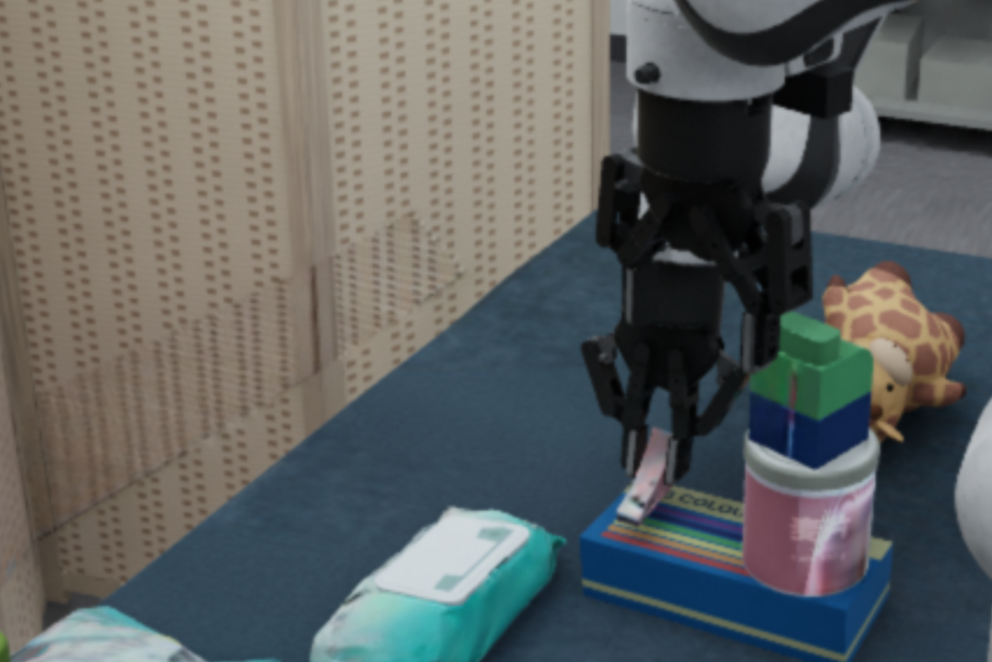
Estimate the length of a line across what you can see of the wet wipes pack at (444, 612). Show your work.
Physical size ≈ 9.5 cm
Edge pixels: (391, 559), (486, 654)
Size in the image = sqrt((486 - 391)^2 + (654 - 559)^2) = 134 px
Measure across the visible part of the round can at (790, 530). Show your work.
Physical size ≈ 9.0 cm
Edge pixels: (743, 528), (870, 535)
Size in the image = sqrt((870 - 743)^2 + (535 - 528)^2) = 127 px
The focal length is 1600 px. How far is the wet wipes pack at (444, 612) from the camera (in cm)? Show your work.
Depth = focal length * physical size / size in the image = 1600 * 9.5 / 134 = 113.4 cm
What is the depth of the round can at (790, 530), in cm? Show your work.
Depth = focal length * physical size / size in the image = 1600 * 9.0 / 127 = 113.4 cm
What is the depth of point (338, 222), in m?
2.082
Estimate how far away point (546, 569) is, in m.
1.196
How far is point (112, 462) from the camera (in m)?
2.268
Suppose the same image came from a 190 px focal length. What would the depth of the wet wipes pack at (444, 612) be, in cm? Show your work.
Depth = focal length * physical size / size in the image = 190 * 9.5 / 134 = 13.5 cm
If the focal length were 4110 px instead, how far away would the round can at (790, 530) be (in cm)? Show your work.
Depth = focal length * physical size / size in the image = 4110 * 9.0 / 127 = 291.3 cm
